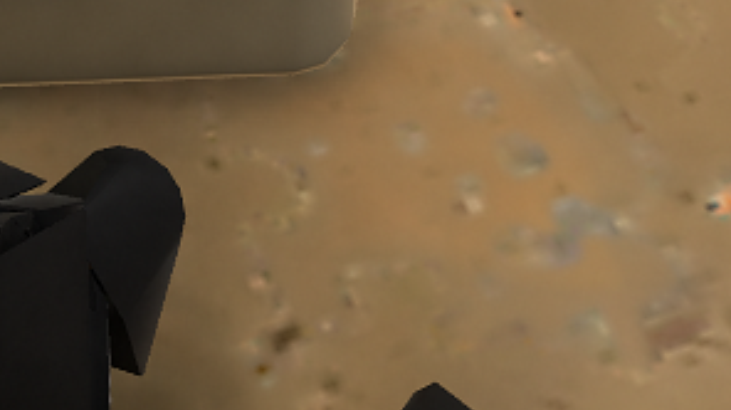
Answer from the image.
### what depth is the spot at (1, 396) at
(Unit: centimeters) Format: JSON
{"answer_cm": 9.3}

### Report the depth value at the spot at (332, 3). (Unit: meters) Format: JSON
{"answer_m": 0.169}

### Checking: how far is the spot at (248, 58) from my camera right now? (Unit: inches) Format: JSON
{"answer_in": 6.9}

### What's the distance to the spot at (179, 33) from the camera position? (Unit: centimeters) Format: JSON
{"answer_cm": 16.9}

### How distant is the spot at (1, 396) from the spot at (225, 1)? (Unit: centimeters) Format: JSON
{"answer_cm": 8.1}

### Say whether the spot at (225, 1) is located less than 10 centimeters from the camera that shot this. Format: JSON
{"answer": false}

